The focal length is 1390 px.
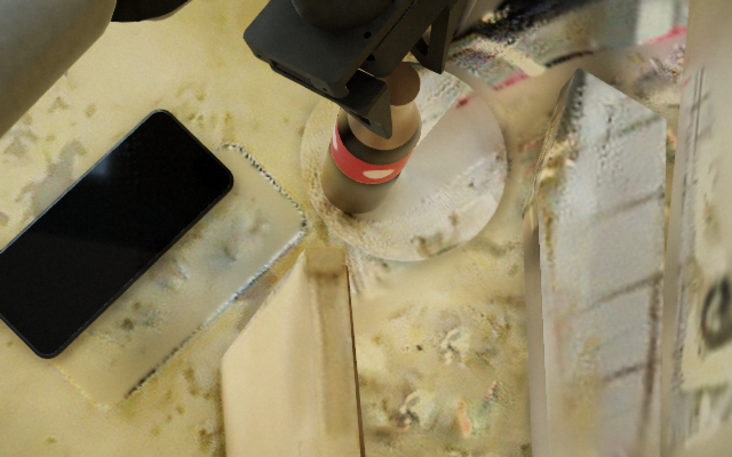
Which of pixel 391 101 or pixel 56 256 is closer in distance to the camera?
pixel 391 101

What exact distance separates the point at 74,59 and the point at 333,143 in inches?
13.35

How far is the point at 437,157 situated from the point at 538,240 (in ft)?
0.33

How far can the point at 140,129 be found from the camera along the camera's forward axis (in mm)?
952

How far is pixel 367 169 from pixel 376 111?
0.485ft

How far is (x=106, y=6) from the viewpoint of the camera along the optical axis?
1.732 ft

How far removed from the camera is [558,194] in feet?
3.06

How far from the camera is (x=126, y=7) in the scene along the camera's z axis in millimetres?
546

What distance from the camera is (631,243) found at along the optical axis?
3.057 feet

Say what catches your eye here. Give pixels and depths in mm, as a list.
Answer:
- black phone (46, 290): 922 mm
- cardboard box (276, 367): 818 mm
- grey box (575, 397): 906 mm

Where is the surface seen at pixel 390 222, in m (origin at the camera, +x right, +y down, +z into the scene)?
(0.017, -0.004, 0.962)

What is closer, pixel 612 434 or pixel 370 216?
pixel 612 434

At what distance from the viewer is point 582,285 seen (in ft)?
3.02

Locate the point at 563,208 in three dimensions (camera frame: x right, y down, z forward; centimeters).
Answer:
(13.3, -1.3, 93.2)

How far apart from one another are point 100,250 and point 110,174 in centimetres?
5.3

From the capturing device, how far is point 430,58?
29.63 inches

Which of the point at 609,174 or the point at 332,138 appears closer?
the point at 332,138

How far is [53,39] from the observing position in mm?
510
